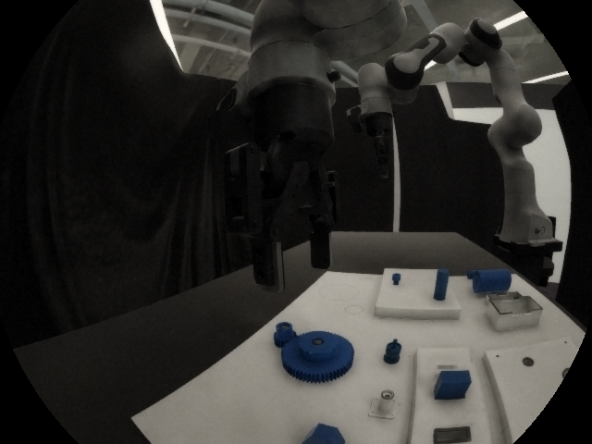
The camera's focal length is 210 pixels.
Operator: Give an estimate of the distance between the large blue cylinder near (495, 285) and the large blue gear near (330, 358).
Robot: 256 mm
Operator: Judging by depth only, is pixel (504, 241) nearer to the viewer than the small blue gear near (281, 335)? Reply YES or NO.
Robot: NO
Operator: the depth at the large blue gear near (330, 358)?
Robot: 146 mm
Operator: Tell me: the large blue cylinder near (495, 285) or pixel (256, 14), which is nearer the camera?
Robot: pixel (256, 14)
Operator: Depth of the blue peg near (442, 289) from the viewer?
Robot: 204 mm
